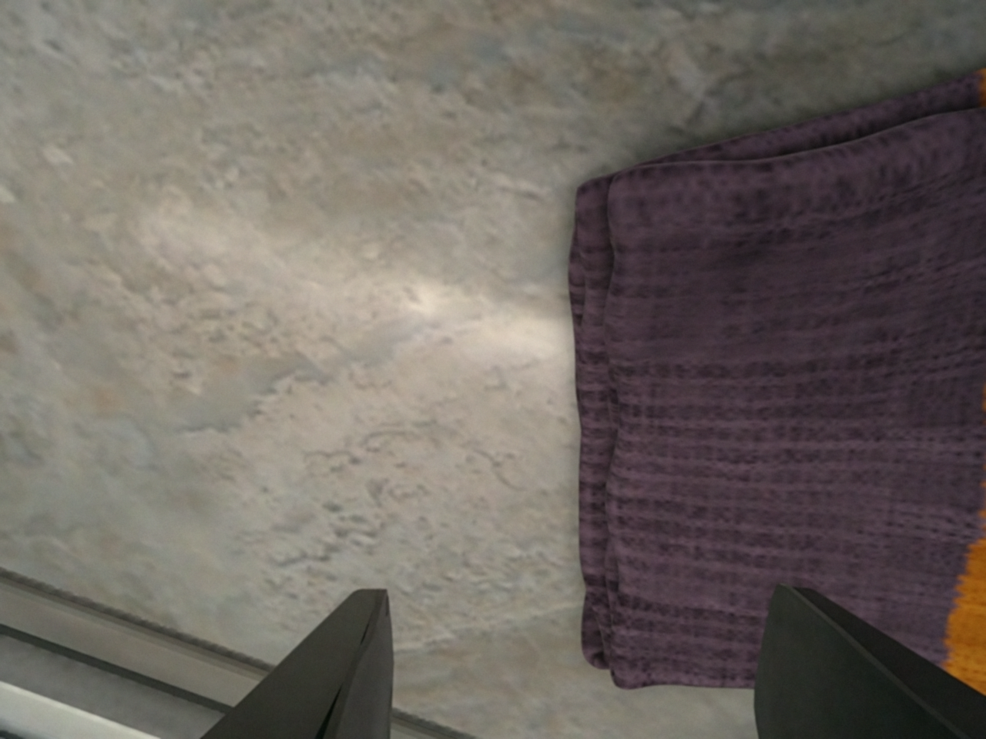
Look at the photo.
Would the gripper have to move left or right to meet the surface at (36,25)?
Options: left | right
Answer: left
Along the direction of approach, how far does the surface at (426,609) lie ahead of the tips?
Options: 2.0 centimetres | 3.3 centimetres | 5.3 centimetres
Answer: 5.3 centimetres
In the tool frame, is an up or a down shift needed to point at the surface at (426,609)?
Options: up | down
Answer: down
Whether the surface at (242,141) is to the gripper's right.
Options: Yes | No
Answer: No
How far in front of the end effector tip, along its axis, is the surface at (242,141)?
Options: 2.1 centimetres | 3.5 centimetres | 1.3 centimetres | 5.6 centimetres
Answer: 5.6 centimetres
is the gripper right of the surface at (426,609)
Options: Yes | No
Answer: Yes
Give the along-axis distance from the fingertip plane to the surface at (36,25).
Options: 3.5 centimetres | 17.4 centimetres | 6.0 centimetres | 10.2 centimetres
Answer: 6.0 centimetres
